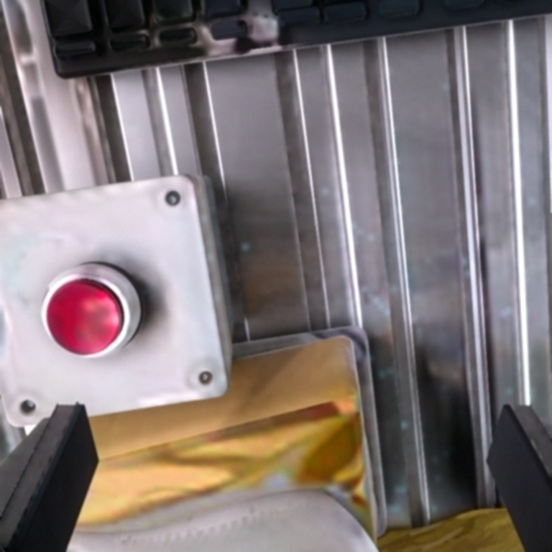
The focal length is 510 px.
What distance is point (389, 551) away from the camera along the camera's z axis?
0.27 m

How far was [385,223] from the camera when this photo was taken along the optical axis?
0.832ft

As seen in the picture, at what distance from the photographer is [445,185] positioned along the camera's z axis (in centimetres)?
23.9

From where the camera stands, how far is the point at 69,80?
22.2 cm

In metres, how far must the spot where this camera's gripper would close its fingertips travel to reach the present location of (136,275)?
0.06

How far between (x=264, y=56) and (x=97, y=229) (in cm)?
11.8

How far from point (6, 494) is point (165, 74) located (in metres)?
0.18

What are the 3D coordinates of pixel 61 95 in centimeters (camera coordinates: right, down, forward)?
(-9.4, -7.9, 22.3)

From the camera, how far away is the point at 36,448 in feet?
0.35

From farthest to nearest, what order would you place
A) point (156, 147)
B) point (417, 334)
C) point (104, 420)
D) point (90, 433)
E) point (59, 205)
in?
point (417, 334), point (156, 147), point (104, 420), point (59, 205), point (90, 433)

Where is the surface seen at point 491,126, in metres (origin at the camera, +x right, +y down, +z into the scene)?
(0.100, -0.069, 0.235)

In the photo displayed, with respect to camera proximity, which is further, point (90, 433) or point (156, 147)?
point (156, 147)

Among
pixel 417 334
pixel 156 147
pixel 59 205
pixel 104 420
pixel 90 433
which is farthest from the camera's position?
pixel 417 334

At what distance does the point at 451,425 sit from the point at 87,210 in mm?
209

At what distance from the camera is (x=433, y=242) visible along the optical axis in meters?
0.24

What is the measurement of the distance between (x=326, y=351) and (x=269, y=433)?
43 millimetres

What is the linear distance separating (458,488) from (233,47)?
0.24 meters

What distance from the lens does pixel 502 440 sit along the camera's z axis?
11.7 cm

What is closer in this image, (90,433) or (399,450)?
(90,433)

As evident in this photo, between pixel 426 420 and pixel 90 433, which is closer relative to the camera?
pixel 90 433

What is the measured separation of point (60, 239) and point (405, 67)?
166 mm

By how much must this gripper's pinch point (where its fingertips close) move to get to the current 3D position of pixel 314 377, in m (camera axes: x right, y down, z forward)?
(0.010, 0.011, 0.040)

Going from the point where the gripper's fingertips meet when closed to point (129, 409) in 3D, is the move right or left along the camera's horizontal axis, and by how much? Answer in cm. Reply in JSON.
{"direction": "left", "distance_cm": 5.3}

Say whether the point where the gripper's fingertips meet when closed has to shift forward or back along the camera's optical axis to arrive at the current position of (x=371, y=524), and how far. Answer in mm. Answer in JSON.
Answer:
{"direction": "forward", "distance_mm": 51}

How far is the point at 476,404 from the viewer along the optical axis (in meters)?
0.28

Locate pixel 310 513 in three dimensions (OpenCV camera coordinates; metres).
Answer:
(0.012, 0.082, 0.175)

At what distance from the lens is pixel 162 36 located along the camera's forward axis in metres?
0.20
